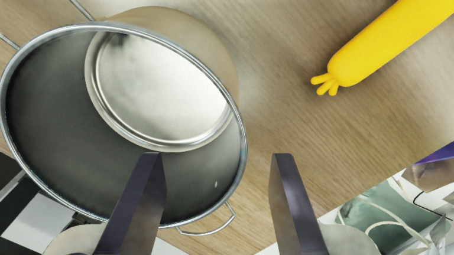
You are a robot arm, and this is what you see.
### What is the Euclidean distance from the gripper fingertips to the silver metal pot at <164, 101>? Tell me briefly.
Around 84 millimetres, I'd say.

### Please tell me the depth of pixel <300, 151> as seen from the camera. Tell me briefly.
Estimated at 181 millimetres.

### Compute the distance along the gripper's forward axis from the finger tips to pixel <333, 0>. Answer in a sentence.
That'd be 74 millimetres.

### Which way is pixel <333, 0> from the fingertips, left or right, and how far? Tell me briefly.
Close to 57 millimetres to the right.

### which way to nudge the arm for pixel <162, 147>, left or right
Tell me briefly.
Easy: left.

### Along the gripper's pointing direction, would pixel <162, 147> lie beyond a 170 millimetres advance? Write 1 for yes and 0 for no.
0

### State the lateral offset of pixel <300, 151> with respect to the gripper tips. Tell me briefly.
54 millimetres to the right.

